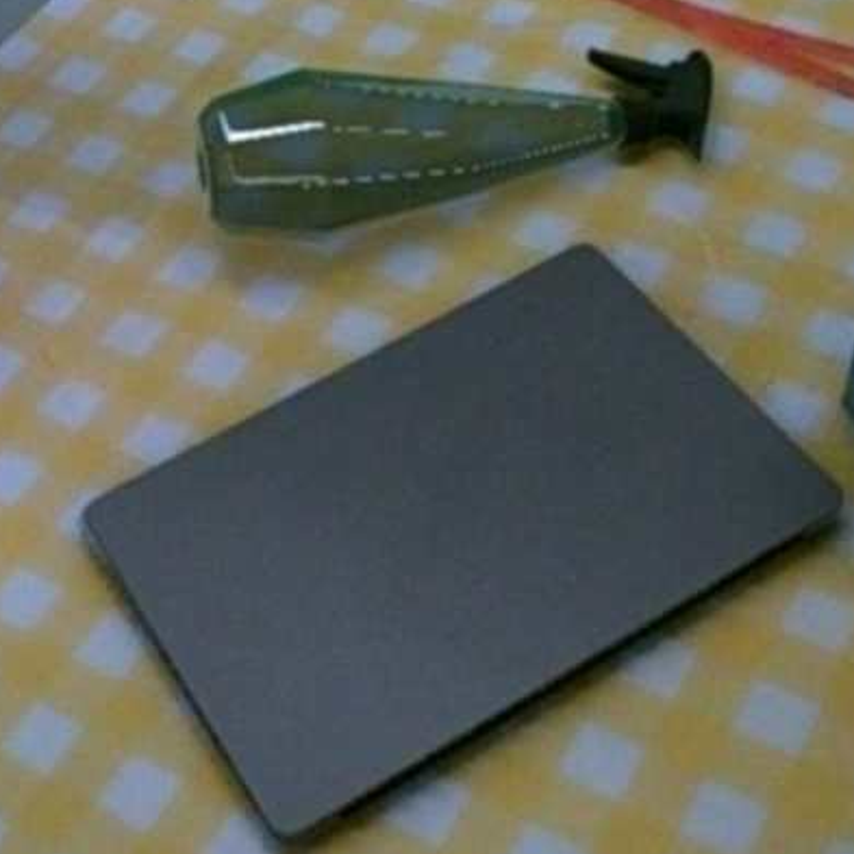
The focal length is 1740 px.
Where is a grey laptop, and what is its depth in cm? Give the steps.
Pixel: (340, 622)
Edges: (178, 685), (712, 360)
Apparent size = sqrt((712 - 178)^2 + (685 - 360)^2) = 625 px
Real size: about 30.5 cm
Depth = focal length * real size / apparent size = 1740 * 30.5 / 625 = 84.9 cm
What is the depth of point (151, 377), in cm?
92.3
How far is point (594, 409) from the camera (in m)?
0.853
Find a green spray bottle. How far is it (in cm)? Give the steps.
Pixel: (298, 144)
Edges: (386, 73), (430, 210)
Apparent size = sqrt((430 - 386)^2 + (210 - 73)^2) = 144 px
Real size: about 7.8 cm
Depth = focal length * real size / apparent size = 1740 * 7.8 / 144 = 94.2 cm
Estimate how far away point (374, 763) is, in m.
0.738
